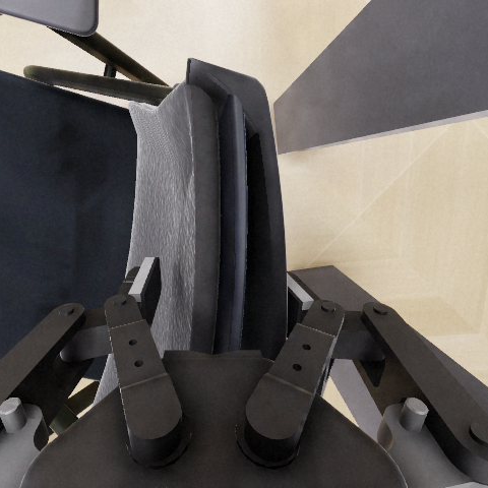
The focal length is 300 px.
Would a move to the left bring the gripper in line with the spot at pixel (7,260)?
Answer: Yes
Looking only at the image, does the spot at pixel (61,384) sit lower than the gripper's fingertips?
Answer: Yes
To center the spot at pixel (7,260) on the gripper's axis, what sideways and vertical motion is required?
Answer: Left 31.1 centimeters and down 13.4 centimeters
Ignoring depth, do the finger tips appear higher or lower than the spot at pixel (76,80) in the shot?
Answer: Lower
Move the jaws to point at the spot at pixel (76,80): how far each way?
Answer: Left 16.4 centimeters and up 11.0 centimeters
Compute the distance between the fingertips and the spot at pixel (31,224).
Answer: Around 39.9 centimeters
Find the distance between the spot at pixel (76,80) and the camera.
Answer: Around 37.2 centimeters
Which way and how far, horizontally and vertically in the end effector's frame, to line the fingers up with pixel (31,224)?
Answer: Left 26.8 centimeters and down 7.8 centimeters
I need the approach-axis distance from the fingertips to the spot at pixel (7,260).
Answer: Around 27.5 centimeters
